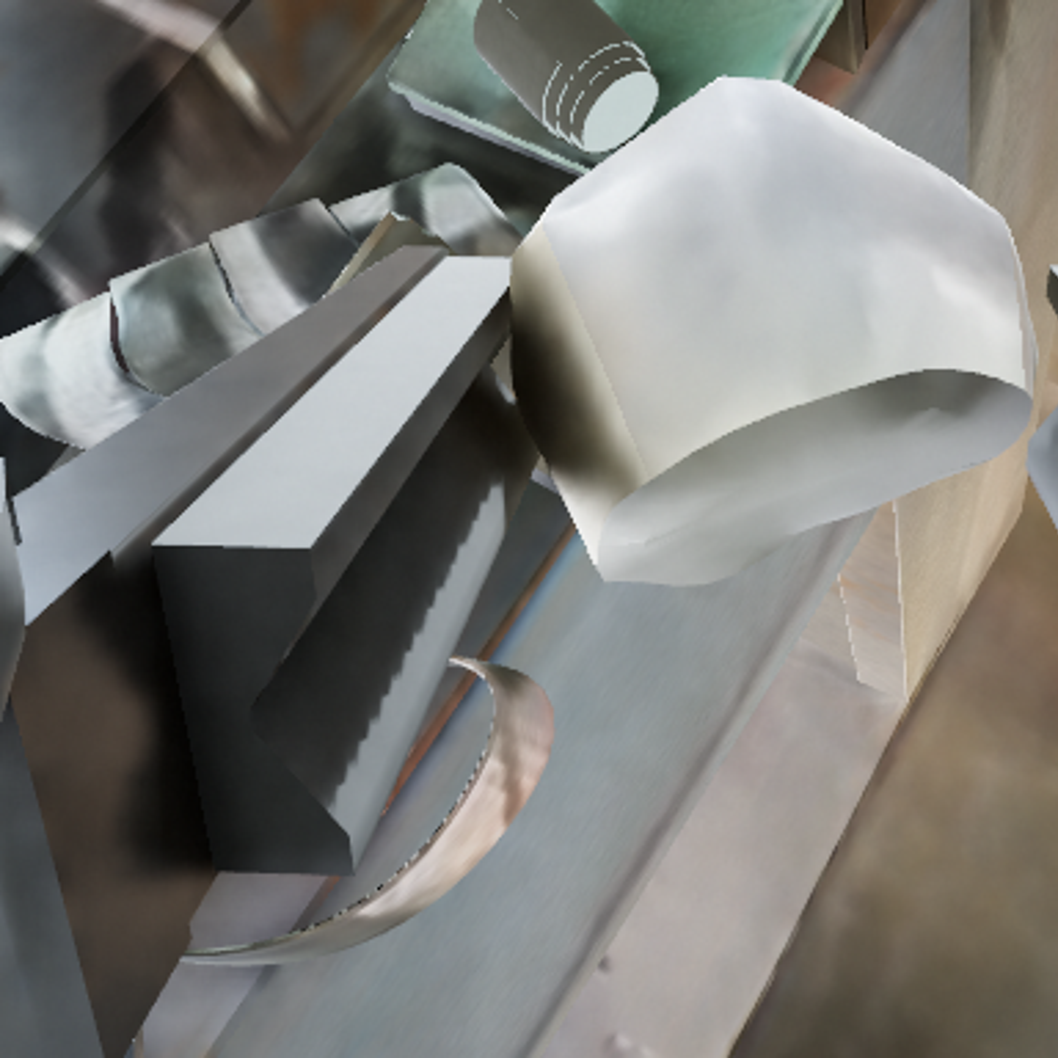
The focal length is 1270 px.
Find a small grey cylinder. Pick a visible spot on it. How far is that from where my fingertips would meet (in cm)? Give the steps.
Where the fingertips would meet: at (783, 355), depth ~ 12.0 cm
Small grey cylinder: at (535, 59), depth ~ 33.4 cm
Forward = object depth - fingertip depth = 33.4 - 12.0 = 21.4 cm
Right of the fingertips ~ -5.2 cm
Down from the fingertips ~ -10.7 cm
Straight-line distance = sqrt(forward**2 + right**2 + down**2) = sqrt(21.4**2 + (-5.2)**2 + (-10.7)**2) = 24.5 cm
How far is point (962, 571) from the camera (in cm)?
104.8
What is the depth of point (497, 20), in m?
0.34
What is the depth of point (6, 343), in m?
0.35
